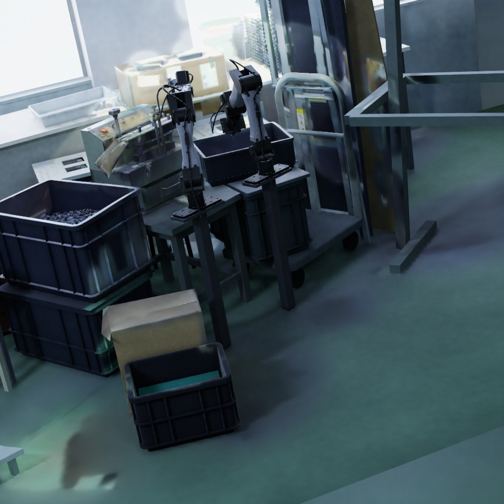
Can you tell whether the black crate at pixel x=188, y=419 is broader than 0.5 feet?

Yes

